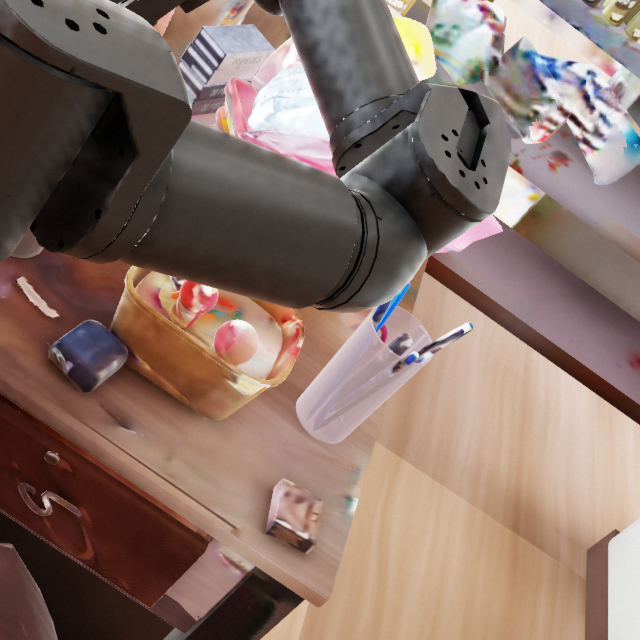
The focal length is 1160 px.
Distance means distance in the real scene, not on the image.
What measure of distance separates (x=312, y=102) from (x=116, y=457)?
397 mm

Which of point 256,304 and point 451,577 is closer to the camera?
point 256,304

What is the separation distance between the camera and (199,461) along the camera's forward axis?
1.050m

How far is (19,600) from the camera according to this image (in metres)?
1.296

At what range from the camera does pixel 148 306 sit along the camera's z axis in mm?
1013

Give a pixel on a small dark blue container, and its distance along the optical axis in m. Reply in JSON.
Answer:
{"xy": [89, 351], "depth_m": 1.025}

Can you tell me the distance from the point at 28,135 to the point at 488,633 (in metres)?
1.936

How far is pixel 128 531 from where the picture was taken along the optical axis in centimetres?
102.6

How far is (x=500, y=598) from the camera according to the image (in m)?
2.350

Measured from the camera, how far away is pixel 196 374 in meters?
1.049

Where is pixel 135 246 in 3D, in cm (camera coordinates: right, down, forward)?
(-9.4, -3.7, 59.0)

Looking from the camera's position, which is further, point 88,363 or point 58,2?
point 88,363

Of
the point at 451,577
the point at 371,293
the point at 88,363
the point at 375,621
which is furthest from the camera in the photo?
the point at 451,577

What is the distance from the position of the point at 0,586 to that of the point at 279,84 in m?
0.628

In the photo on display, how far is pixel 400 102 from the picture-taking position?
0.773m

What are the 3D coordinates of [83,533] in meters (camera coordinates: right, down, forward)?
(-0.212, 0.191, 1.042)

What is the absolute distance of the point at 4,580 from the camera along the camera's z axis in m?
1.279

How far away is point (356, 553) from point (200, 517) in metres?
1.227
